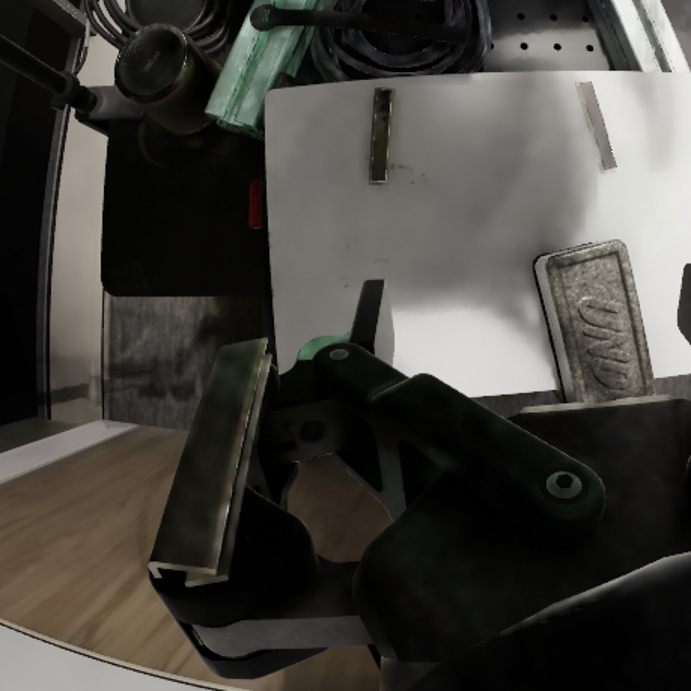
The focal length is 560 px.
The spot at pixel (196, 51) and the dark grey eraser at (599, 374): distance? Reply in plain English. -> Between the spot at pixel (196, 51) and the dark grey eraser at (599, 374), the distance is 32.8 centimetres.
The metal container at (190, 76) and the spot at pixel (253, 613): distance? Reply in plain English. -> Between the metal container at (190, 76) and the spot at pixel (253, 613), the distance is 34.8 centimetres.
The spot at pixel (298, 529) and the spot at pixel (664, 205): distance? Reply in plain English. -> Between the spot at pixel (298, 529) and the spot at pixel (664, 205), the distance is 32.5 centimetres.
